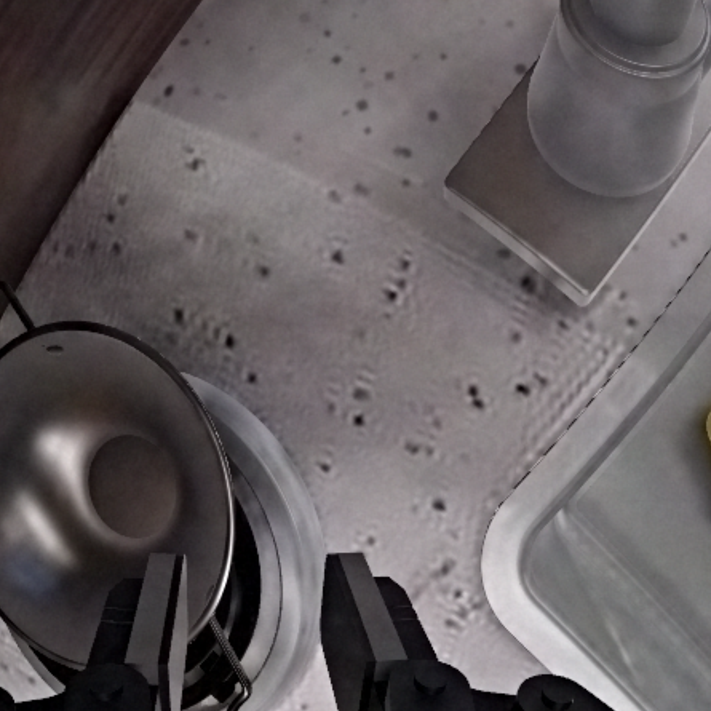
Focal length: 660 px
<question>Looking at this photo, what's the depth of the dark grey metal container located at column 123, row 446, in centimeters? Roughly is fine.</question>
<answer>It's about 19 centimeters away.</answer>
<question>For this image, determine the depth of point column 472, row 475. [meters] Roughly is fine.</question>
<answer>It's roughly 0.18 meters from the lens.</answer>
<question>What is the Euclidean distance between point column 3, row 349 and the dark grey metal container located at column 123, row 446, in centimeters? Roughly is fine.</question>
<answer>Around 5 centimeters.</answer>
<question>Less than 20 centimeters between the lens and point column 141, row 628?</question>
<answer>Yes</answer>
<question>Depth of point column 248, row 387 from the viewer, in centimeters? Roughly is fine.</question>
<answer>About 20 centimeters.</answer>
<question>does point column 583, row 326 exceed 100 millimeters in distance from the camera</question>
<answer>Yes</answer>
